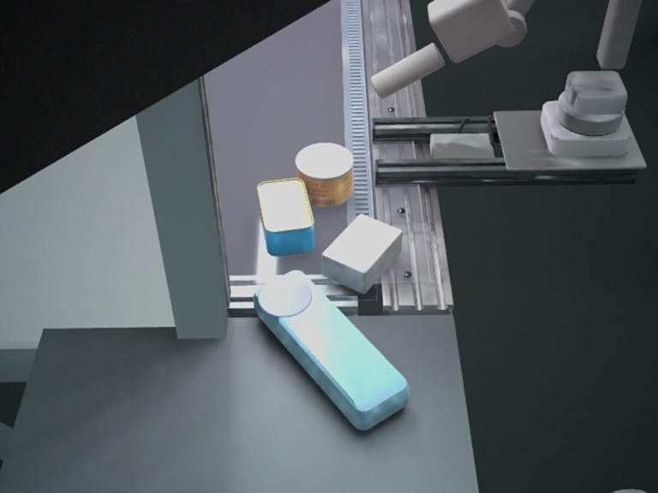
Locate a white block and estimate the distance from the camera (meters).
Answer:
(355, 253), 1.161 meters

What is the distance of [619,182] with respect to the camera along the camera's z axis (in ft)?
4.354

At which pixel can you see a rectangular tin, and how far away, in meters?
[280, 201], 1.233 meters

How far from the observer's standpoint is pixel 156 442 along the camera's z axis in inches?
39.87

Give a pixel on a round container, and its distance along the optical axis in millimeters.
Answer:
[328, 167], 1269 millimeters

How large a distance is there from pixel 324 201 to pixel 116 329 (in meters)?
0.338

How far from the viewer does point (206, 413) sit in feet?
3.416

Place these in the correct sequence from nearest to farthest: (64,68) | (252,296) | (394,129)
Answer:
(64,68)
(252,296)
(394,129)

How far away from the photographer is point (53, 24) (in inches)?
23.13

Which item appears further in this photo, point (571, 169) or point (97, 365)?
point (571, 169)

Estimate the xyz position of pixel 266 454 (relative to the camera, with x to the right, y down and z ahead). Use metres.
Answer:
(-0.069, 0.228, 1.000)

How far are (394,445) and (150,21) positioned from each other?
1.831 feet

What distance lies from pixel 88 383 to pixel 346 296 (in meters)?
0.335

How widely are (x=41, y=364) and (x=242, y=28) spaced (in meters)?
0.561

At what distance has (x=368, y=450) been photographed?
1.002 m

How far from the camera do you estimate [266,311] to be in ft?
3.581

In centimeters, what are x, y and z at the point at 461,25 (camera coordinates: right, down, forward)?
(17.3, -29.0, 119.3)

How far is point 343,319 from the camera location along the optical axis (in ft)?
3.547

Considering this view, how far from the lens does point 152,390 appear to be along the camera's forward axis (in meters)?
1.067

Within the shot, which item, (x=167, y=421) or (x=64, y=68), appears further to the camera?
(x=167, y=421)
